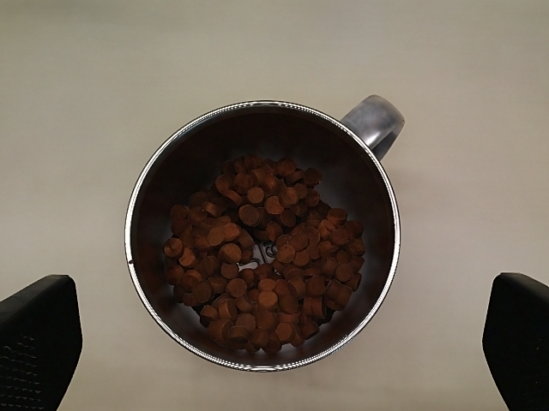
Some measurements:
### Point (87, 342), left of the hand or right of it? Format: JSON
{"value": "left"}

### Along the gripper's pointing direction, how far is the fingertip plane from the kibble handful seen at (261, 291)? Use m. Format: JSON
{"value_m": 0.057}

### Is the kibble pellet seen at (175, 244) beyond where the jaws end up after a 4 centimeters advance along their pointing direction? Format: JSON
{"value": true}

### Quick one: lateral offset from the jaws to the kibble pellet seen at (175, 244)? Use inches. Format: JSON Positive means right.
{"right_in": -1.5}

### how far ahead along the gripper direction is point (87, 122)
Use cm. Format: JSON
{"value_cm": 13.9}

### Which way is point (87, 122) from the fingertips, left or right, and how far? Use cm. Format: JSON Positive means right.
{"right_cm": -9.1}

